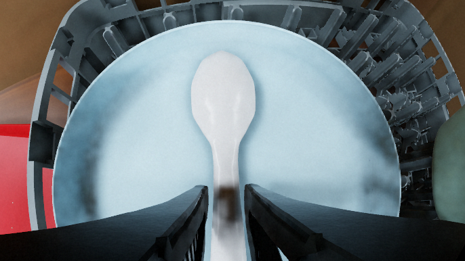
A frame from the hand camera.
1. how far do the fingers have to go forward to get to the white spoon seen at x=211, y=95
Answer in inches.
about 0.8 inches
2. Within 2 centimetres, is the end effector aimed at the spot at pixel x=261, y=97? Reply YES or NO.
NO
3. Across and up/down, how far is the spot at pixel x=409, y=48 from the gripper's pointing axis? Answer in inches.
right 13.1 inches / up 5.1 inches
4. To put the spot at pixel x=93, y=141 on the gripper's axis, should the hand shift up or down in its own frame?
up
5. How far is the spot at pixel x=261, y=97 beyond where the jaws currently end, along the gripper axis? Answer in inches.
about 1.3 inches
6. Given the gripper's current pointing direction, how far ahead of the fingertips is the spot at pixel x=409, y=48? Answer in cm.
about 14.7 centimetres
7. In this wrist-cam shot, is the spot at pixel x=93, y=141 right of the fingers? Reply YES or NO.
NO
